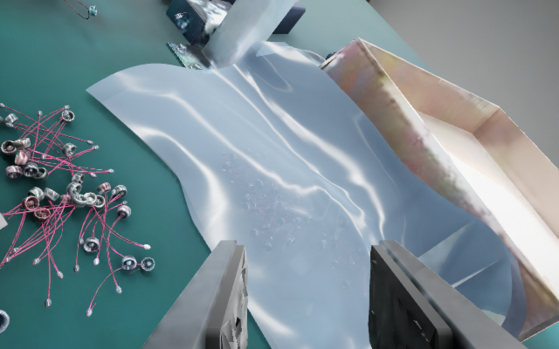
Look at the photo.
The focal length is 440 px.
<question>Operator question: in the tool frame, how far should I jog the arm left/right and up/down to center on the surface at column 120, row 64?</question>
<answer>13.1 cm to the left and 8.6 cm up</answer>
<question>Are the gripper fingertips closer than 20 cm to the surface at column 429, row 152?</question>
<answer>no</answer>
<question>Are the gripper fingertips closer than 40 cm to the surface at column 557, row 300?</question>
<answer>yes</answer>
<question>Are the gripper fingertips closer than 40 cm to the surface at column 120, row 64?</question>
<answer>yes</answer>
